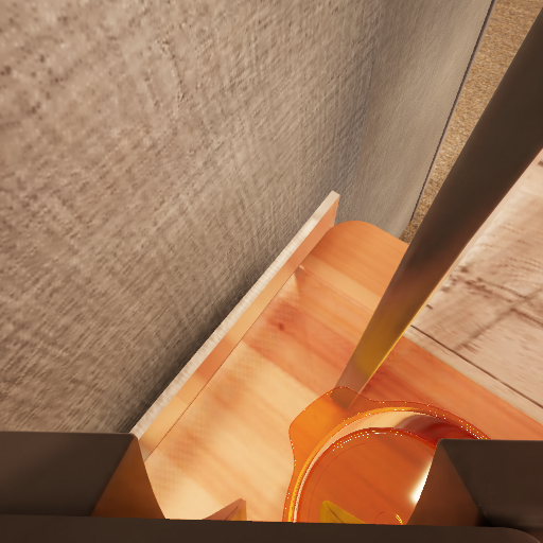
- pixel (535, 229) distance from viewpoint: 107 millimetres.
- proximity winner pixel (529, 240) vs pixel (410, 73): Pixel (529, 240).
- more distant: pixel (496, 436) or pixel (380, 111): Pixel (380, 111).
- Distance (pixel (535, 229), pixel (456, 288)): 43 millimetres.
